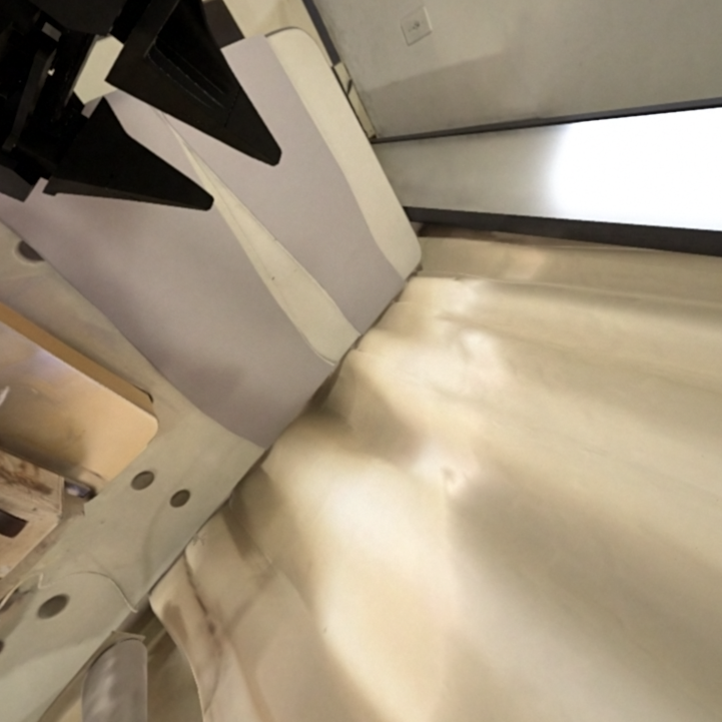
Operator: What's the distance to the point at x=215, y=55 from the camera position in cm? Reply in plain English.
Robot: The distance between the camera and the point at x=215, y=55 comes out to 12.1 centimetres.
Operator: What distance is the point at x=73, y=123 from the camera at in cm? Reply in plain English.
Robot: Along the camera's viewing axis, the point at x=73, y=123 is 16.7 centimetres out.
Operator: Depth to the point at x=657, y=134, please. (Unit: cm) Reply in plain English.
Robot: The picture puts the point at x=657, y=134 at a depth of 59.8 centimetres.
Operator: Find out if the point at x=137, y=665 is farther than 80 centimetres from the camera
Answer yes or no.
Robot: No
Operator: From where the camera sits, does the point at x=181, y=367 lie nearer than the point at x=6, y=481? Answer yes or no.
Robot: No
